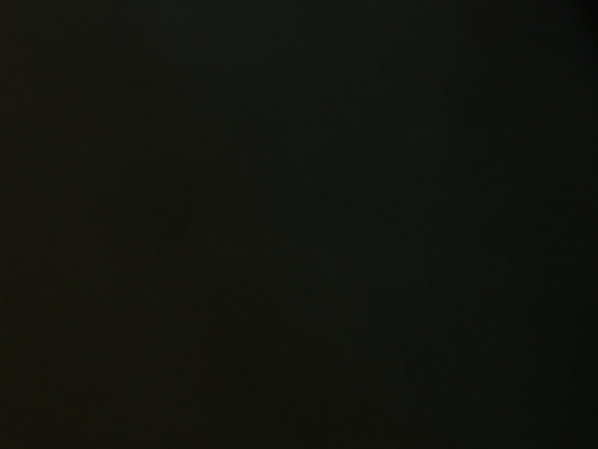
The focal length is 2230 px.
Q: Tell me how far it is between pixel (239, 246) and pixel (519, 385). Use centimeters.
A: 6.7cm
Q: Pixel (179, 288) from pixel (475, 226), distance in centimeters?
A: 7.4cm
Q: Depth estimate for pixel (239, 246), please. Use centimeters.
A: 48.2cm
Q: Pixel (475, 226) is how far from the camera in centimeters?
A: 50.5cm
